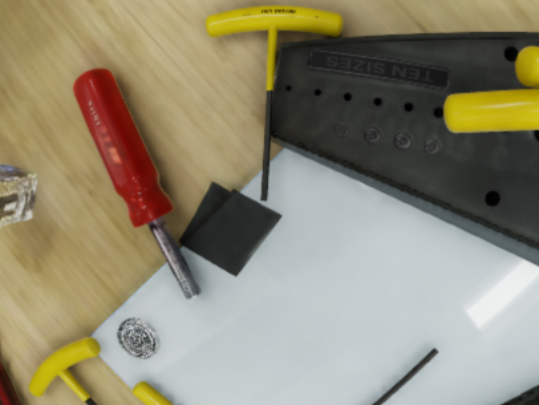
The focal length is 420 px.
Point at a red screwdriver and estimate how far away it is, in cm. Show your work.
Pixel: (152, 201)
Edges: (86, 71), (190, 298)
Span in pixels = √((190 − 86)² + (298 − 71)²) = 250 px
Physical span ≈ 15.2 cm
Distance from the camera = focal length × physical span / span in pixels = 420 × 15.2 / 250 = 25.5 cm
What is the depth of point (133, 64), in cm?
26.2
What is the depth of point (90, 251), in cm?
27.9
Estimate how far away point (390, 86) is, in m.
0.21
